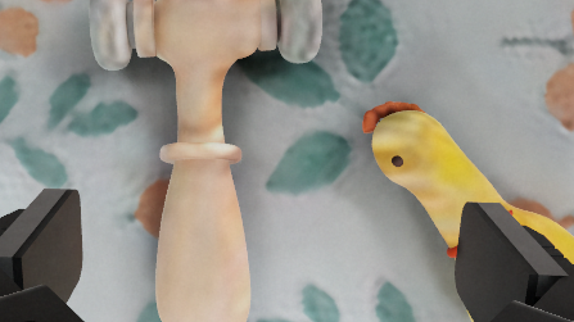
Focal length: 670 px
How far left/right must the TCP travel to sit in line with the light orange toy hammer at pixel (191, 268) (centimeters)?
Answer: 2.3 cm left
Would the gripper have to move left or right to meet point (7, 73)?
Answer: Left
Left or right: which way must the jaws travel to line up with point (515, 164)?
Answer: Right
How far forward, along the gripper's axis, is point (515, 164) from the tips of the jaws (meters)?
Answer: 0.085 m
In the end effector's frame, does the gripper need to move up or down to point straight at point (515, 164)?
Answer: Down
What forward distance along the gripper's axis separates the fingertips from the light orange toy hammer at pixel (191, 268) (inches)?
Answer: 1.6 in
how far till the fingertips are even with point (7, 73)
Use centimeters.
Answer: 9.8 cm
